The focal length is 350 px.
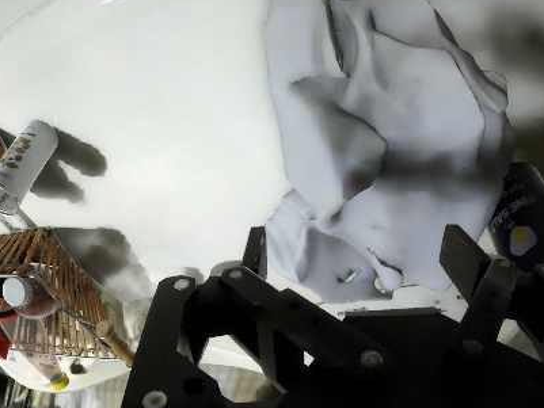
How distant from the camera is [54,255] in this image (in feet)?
1.26

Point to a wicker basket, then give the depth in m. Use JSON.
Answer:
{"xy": [107, 334], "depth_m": 0.332}

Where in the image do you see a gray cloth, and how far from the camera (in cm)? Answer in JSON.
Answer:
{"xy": [369, 155], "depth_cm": 22.4}

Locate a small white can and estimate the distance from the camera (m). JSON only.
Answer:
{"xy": [12, 168], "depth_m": 0.245}

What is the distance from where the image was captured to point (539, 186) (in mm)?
276

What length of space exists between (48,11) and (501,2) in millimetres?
354

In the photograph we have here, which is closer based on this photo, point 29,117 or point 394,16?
point 394,16

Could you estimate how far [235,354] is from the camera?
18.58 inches

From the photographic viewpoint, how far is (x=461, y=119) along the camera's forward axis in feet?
0.69

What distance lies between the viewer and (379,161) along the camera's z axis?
22.4 centimetres

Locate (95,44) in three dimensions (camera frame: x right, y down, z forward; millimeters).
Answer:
(-142, -128, 236)

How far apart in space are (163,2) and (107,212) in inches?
10.05

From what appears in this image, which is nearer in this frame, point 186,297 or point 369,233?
point 186,297

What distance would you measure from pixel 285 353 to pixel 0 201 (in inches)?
11.47

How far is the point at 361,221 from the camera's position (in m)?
0.28

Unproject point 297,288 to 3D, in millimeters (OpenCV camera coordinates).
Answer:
(36, 118, 483)

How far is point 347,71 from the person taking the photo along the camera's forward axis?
251 millimetres

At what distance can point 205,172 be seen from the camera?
340 millimetres

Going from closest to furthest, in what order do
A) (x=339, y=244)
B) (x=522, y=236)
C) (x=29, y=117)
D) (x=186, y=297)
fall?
(x=186, y=297)
(x=522, y=236)
(x=29, y=117)
(x=339, y=244)

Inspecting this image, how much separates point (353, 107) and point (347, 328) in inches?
7.73
